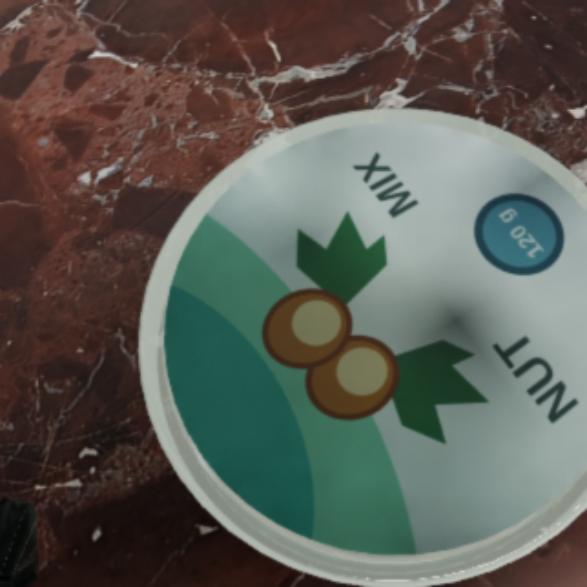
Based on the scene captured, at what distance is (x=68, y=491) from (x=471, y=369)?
136mm

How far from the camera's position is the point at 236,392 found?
8.8 centimetres

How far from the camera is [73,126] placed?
22.9 centimetres

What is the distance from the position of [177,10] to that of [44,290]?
0.467ft

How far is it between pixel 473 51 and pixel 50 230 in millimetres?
179

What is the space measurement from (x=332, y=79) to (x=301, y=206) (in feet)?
0.471

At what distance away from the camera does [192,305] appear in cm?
9.4

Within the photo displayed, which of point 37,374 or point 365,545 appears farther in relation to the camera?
point 37,374

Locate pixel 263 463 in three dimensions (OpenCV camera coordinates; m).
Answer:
(-0.004, 0.024, 0.083)

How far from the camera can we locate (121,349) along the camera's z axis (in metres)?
0.189

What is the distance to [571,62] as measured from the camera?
0.215 m

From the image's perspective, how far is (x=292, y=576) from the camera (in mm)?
157

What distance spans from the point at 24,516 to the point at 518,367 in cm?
7.5

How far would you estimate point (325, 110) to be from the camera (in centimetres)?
21.8

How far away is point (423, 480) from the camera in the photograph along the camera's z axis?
80mm

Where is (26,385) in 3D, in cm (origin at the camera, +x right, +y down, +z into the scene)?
(-8.6, 3.4, 18.6)

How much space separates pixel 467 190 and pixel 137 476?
0.419 ft

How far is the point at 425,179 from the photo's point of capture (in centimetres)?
9.8

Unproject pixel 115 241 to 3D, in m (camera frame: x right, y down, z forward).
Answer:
(-0.062, -0.016, 0.205)
